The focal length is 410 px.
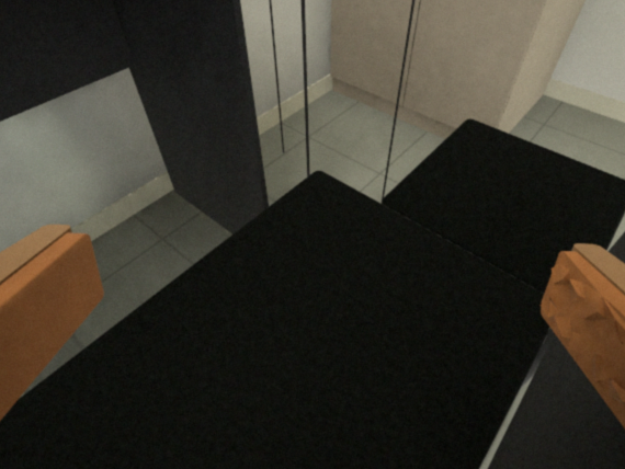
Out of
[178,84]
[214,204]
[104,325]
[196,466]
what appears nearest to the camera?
[196,466]

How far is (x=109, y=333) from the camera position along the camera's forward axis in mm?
535

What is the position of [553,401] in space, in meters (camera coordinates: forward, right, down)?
(0.287, 0.171, 0.118)

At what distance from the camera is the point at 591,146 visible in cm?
143.7

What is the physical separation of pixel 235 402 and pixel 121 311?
68.1 cm

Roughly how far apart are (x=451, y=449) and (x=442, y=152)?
20.39 inches

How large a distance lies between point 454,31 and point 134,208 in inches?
43.61

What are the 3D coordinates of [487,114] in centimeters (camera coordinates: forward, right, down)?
(129.0, 56.5, -38.9)

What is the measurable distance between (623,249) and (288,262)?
15.75 inches

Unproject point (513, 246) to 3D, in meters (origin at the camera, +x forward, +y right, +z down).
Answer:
(0.617, 0.309, 0.017)

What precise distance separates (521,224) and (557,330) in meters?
0.656

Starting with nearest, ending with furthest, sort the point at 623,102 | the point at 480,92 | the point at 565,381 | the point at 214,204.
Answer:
the point at 565,381, the point at 214,204, the point at 480,92, the point at 623,102

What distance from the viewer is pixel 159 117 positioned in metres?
1.050

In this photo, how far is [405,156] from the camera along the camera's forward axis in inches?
55.74

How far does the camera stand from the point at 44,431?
1.511 feet

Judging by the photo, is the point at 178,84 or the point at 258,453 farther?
the point at 178,84

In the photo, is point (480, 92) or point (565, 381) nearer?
point (565, 381)

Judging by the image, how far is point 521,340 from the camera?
517 mm

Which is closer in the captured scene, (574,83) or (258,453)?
(258,453)

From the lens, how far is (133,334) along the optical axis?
53.4 centimetres

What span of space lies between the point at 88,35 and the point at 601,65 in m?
1.683

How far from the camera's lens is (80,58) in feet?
2.843

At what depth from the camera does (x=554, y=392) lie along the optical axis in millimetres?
298
